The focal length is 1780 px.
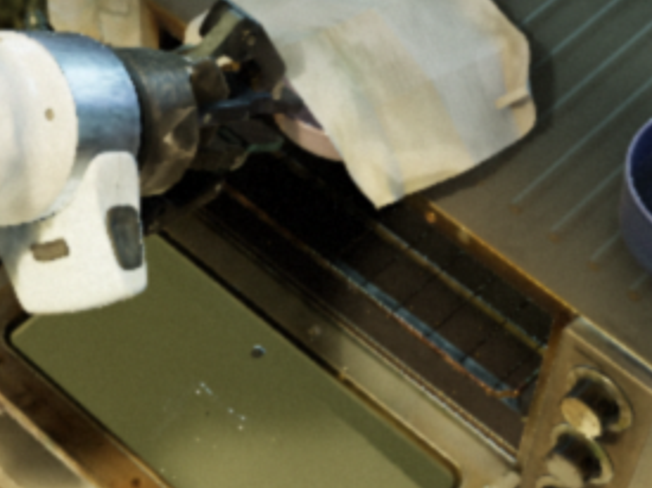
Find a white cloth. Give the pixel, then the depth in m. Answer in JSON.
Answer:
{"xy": [380, 86], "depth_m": 0.993}

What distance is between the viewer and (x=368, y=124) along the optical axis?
38.49 inches

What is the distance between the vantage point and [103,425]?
1.143 meters

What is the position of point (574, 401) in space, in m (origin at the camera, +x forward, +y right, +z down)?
(0.980, 0.137, 0.087)

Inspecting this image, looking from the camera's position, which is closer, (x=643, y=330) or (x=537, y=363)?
(x=643, y=330)

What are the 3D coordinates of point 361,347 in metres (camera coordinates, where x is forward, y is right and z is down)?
(1.185, 0.024, 0.069)

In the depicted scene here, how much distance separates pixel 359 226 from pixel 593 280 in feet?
0.928

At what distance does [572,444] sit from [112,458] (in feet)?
0.968

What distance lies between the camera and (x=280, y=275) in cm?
121.5

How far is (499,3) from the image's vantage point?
112.7cm

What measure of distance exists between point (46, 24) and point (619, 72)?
393 millimetres

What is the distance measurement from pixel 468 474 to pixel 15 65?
1.569ft

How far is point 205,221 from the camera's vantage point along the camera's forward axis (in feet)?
4.071

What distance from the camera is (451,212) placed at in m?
1.024

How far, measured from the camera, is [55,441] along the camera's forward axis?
1131 mm

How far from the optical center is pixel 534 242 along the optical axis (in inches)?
39.90

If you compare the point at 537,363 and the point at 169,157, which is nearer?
the point at 169,157
